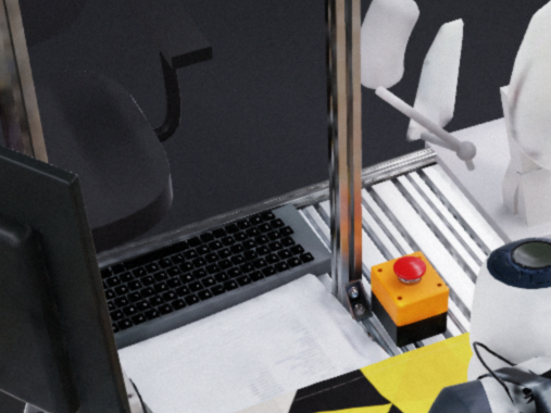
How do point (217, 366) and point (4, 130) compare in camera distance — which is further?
point (217, 366)

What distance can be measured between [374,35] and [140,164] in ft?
2.665

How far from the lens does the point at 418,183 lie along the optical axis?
2032mm

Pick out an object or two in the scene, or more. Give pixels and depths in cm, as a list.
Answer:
- keyboard (197,263): 189.2 cm
- orange button box (405,308): 175.4 cm
- printed sheet (290,322): 182.7 cm

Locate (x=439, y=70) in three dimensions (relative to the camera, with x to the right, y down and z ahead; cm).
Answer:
(21.0, -17.5, 187.8)

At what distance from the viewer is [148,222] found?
2443 millimetres

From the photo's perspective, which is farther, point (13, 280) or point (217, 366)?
point (217, 366)

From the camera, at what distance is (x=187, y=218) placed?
3112 mm

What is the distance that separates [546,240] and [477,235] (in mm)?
851

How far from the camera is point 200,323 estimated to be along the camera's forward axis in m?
1.836

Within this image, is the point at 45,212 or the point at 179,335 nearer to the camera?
the point at 45,212

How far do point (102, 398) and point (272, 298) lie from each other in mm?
468

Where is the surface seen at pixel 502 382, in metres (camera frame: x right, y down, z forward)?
(0.157, 0.121, 1.011)

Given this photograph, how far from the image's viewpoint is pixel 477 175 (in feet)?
6.608

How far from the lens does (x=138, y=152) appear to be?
2527 mm

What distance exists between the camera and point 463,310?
6.088ft

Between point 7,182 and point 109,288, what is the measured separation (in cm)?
61.6

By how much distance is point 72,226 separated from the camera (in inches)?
49.48
